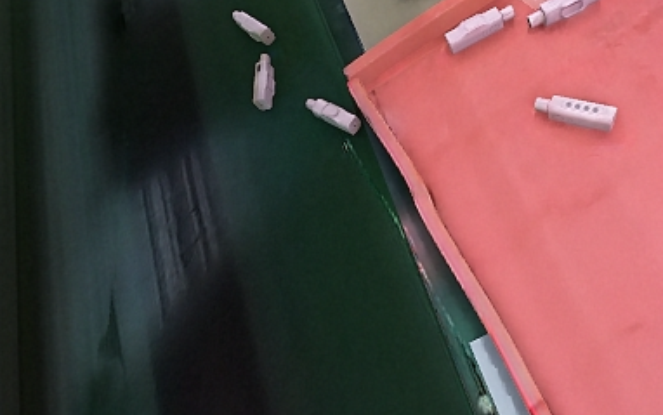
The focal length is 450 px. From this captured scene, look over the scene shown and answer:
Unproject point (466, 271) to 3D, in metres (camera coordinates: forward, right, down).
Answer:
(0.276, 0.096, 0.042)

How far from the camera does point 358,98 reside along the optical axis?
0.384 m

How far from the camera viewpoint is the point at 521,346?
0.812 ft

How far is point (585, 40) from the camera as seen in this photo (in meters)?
0.315

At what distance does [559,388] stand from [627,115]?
0.636ft

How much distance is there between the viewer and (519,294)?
10.32 inches

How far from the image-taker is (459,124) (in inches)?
13.43

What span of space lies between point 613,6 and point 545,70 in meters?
0.072

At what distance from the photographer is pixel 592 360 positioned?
8.73 inches

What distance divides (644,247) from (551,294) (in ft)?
0.217

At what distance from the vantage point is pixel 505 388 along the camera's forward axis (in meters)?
0.251

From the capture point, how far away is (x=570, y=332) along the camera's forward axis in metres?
0.235

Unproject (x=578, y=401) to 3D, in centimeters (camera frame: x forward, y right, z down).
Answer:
(21.6, 14.9, 11.3)

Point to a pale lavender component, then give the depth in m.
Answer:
(479,26), 0.353 m
